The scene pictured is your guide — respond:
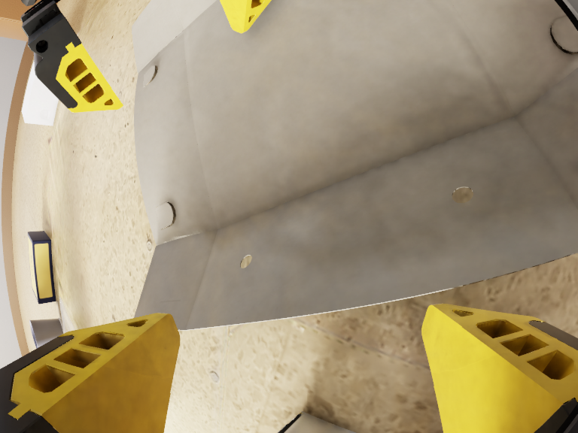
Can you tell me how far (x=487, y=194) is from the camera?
3.72 inches

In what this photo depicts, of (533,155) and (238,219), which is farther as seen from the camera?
(238,219)

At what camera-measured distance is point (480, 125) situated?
117 millimetres

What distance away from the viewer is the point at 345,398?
16.1 cm

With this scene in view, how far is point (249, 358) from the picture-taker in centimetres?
20.3

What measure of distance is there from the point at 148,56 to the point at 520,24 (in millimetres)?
324

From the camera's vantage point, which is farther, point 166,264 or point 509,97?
point 166,264

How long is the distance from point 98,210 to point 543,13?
0.47 meters

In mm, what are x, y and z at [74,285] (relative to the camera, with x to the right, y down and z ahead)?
(-399, 128, 441)

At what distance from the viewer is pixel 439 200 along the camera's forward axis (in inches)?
4.25

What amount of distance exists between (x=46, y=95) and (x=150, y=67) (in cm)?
51.0

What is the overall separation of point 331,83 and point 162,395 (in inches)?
6.64

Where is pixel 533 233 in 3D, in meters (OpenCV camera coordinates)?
(0.079, 0.005, 0.073)

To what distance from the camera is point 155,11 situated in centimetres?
24.8

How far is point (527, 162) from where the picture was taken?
90 mm

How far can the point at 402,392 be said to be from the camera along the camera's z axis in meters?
0.14

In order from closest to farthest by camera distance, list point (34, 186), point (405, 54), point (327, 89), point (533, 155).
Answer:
point (533, 155) → point (405, 54) → point (327, 89) → point (34, 186)
